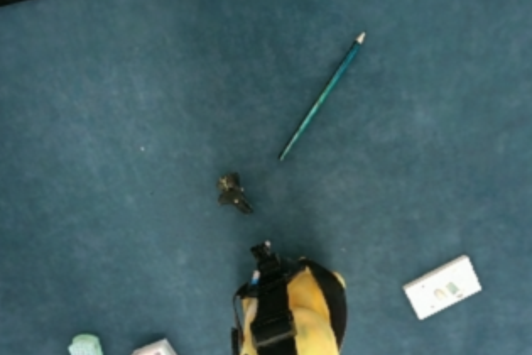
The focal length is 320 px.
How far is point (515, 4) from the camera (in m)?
0.363
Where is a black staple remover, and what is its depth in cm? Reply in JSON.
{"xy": [238, 202], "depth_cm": 39.0}
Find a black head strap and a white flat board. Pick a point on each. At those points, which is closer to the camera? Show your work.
Black head strap: at (271, 274), depth ~ 36.7 cm
White flat board: at (431, 284), depth ~ 46.1 cm
Depths: 36.7 < 46.1
Answer: black head strap
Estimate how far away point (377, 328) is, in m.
0.492
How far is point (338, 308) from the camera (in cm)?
36.2
